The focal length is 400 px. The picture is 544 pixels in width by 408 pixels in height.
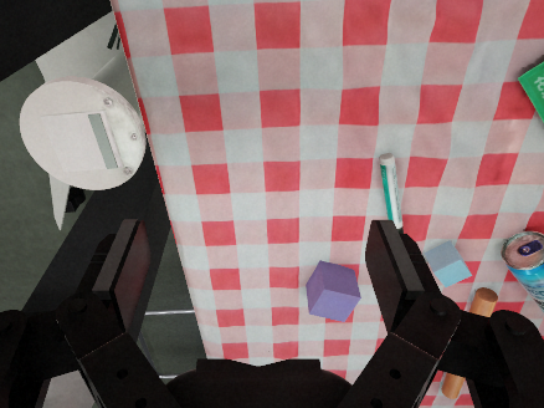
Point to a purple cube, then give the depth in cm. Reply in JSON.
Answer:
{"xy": [327, 286], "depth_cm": 50.7}

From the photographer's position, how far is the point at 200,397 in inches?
3.67

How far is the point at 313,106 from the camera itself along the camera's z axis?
0.42 meters

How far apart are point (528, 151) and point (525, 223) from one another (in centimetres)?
10.5

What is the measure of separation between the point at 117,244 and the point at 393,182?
1.217 ft

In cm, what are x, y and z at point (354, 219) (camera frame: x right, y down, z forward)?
(10.1, 1.9, 50.3)

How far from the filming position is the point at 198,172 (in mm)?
458

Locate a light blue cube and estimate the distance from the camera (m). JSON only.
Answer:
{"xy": [452, 273], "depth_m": 0.509}

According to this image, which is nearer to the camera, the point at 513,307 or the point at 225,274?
the point at 225,274

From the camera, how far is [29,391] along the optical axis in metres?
0.11

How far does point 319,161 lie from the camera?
1.485 ft

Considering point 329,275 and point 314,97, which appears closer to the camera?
point 314,97

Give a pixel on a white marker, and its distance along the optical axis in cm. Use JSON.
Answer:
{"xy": [393, 215], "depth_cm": 48.1}

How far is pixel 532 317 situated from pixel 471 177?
0.982ft

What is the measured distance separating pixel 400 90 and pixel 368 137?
0.06 metres

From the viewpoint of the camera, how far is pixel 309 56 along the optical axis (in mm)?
383

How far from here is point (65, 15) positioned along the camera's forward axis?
1.765 feet

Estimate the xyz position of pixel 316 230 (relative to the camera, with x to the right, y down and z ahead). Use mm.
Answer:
(55, 34, 514)

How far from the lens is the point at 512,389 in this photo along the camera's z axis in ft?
0.32

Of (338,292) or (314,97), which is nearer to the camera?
(314,97)
